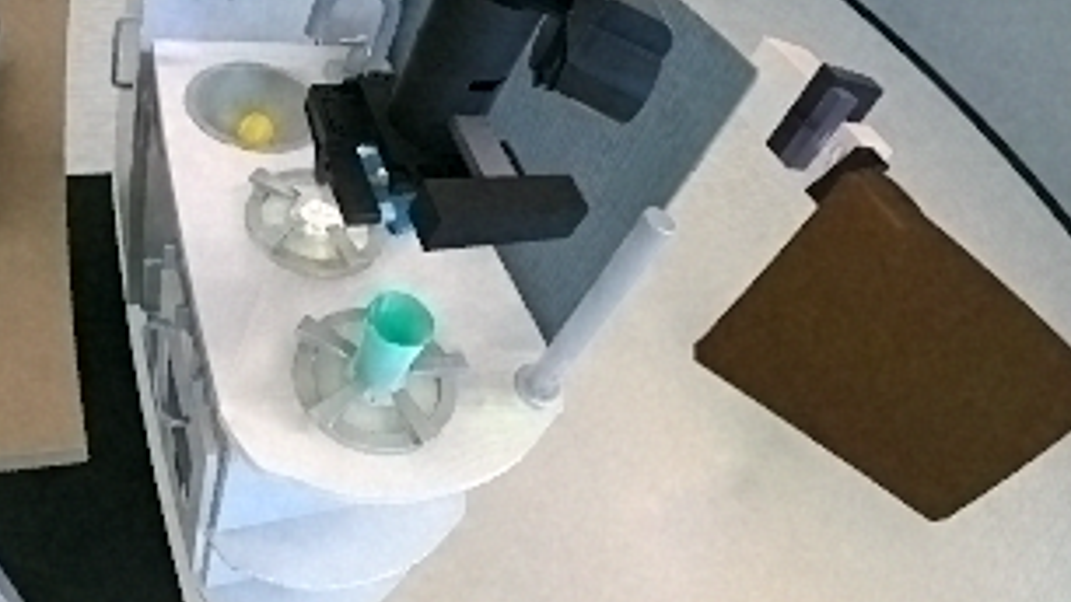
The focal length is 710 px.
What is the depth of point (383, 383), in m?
0.516
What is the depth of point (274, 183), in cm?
62.5
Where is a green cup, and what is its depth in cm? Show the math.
Pixel: (386, 330)
Opposite edges: (357, 377), (416, 299)
Size in pixels = √((416 - 357)² + (377 - 299)²) = 98 px
Actual size ≈ 7.3 cm
Depth = focal length × actual size / size in pixels = 710 × 7.3 / 98 = 52.9 cm
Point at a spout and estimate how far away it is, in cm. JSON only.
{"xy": [390, 12], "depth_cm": 69.8}
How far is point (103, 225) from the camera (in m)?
1.171
